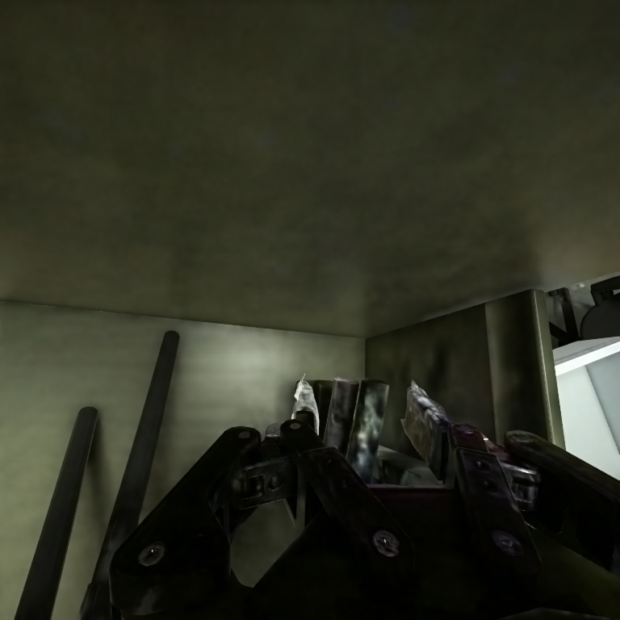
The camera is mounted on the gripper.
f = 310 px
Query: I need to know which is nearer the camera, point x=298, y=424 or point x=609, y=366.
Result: point x=298, y=424
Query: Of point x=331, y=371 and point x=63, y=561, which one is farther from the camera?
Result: point x=331, y=371
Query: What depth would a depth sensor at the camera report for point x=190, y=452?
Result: about 23.7 cm
